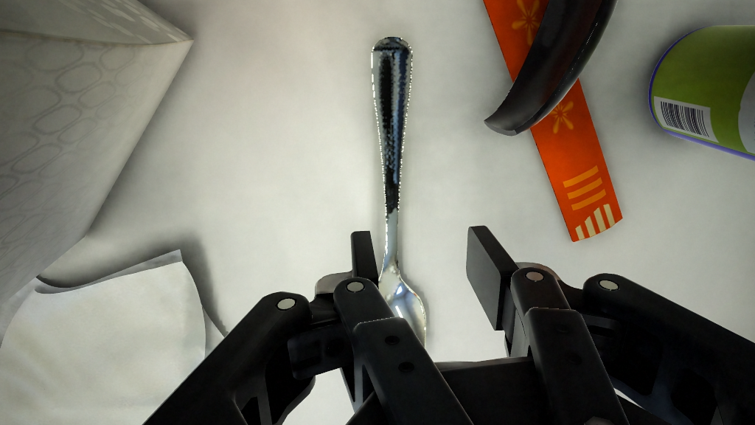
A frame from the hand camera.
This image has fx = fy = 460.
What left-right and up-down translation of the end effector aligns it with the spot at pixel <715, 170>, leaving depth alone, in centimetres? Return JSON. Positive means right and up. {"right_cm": 16.4, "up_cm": 0.9}
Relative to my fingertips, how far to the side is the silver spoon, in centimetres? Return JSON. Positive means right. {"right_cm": -0.5}
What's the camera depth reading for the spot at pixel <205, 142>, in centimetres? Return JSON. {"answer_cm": 20.6}
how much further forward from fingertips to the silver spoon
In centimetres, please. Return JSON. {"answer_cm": 5.3}
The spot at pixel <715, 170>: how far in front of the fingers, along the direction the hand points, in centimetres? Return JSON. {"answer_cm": 5.6}
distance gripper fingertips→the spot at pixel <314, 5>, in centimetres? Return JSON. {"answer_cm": 10.9}
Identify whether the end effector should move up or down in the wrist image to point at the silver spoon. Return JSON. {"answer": "up"}
